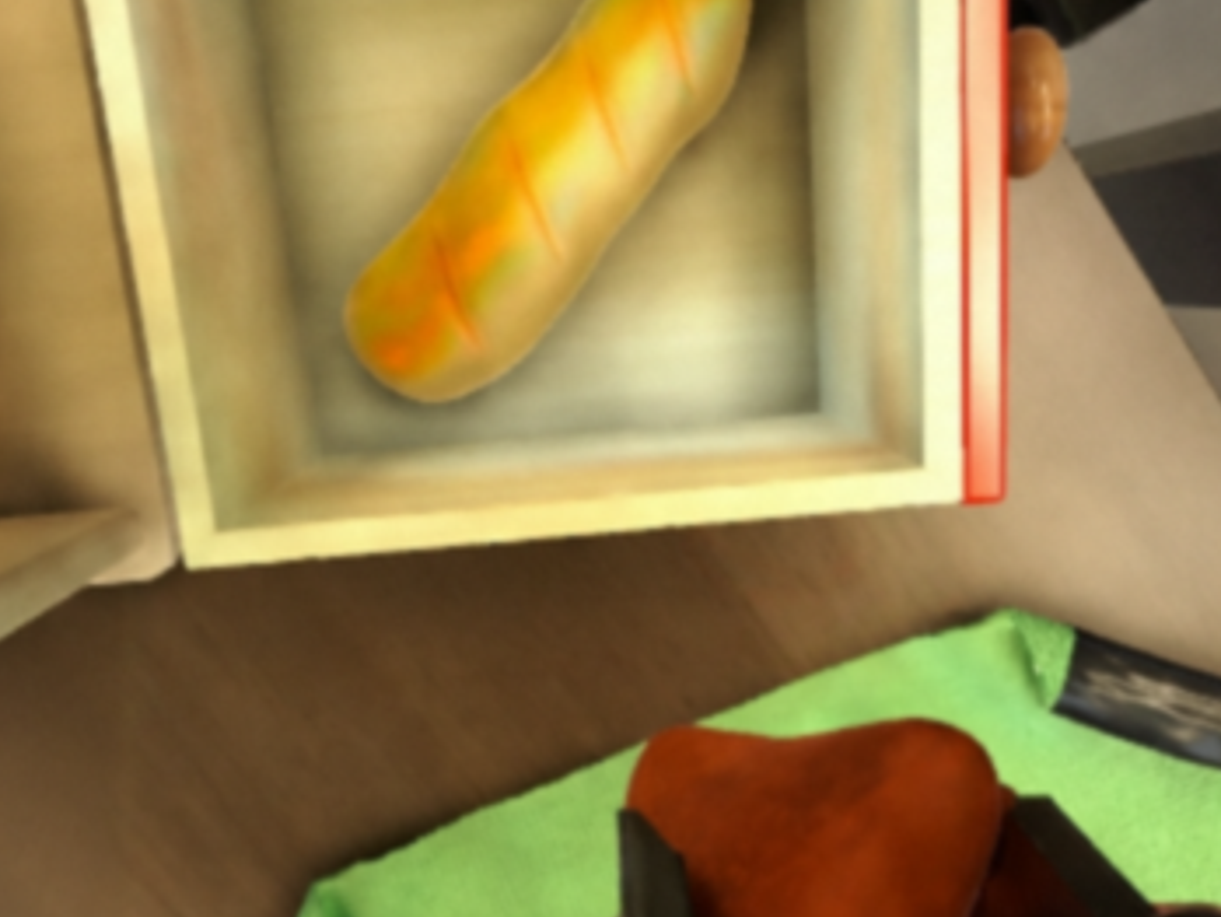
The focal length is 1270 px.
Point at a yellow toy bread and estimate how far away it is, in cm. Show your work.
Position in the image: (470, 327)
Edge pixels: (487, 112), (626, 220)
Apparent size = sqrt((626 - 487)^2 + (220 - 112)^2) = 176 px
Real size ≈ 3.2 cm
Depth = focal length * real size / apparent size = 1270 * 3.2 / 176 = 23.1 cm
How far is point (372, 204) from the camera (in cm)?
25.1
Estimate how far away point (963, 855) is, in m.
0.135
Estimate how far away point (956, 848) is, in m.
0.134
